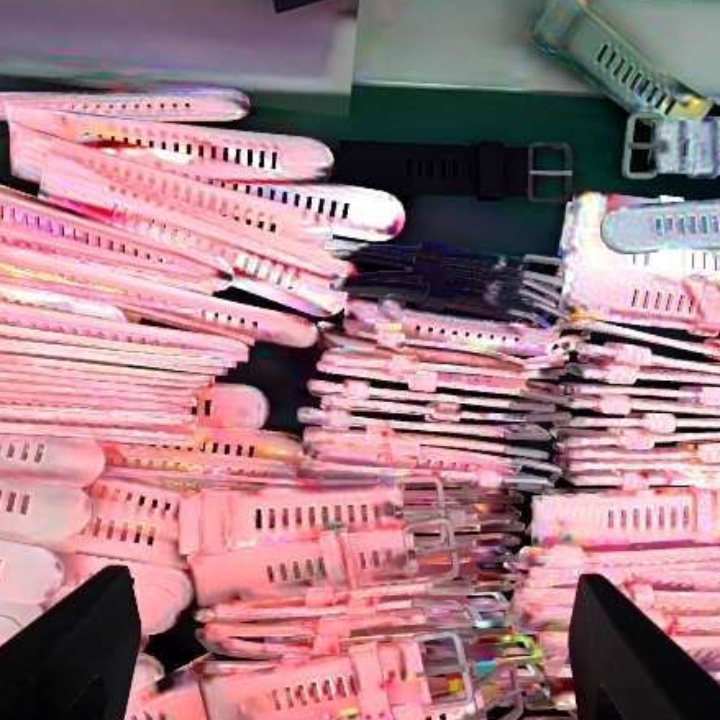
Prompt: Estimate how far from the lens the short black buckle strap at (360, 163) is. Roughly is fine. Write numbers in words.
Response: Twelve inches.

Prompt: Please determine how far apart the long pink strap at (48, 519) and the short pink strap at (337, 550) are. Roughly is fine. Write numbers in words.
Response: Four inches.

Prompt: What depth does the camera see the pale pink straps at (709, 277) at? Roughly is fine. Write numbers in words.
Response: Twelve inches.

Prompt: I'm wondering whether the short black buckle strap at (360, 163) is less wide than 0.4 inches. Return a boolean.
Response: False

Prompt: Along its longest axis, how long is the short black buckle strap at (360, 163)? Roughly is fine. Write numbers in words.
Response: Four inches.

